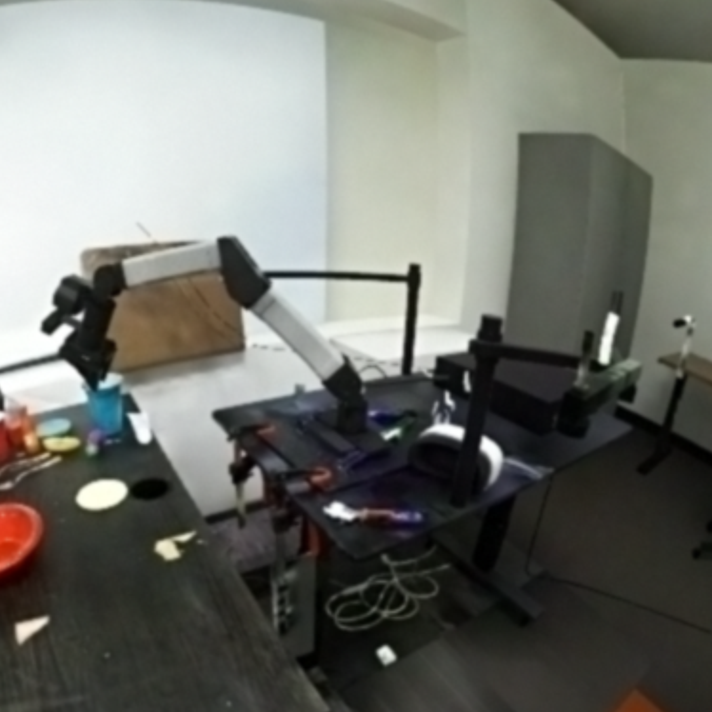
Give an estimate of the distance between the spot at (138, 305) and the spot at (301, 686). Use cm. 127.9
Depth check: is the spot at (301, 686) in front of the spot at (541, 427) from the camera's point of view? yes
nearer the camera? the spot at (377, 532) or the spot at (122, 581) spot at (122, 581)
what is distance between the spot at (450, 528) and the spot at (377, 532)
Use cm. 136.2
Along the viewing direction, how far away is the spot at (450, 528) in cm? 188.8
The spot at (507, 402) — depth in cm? 113.0
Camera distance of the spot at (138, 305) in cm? 136.9
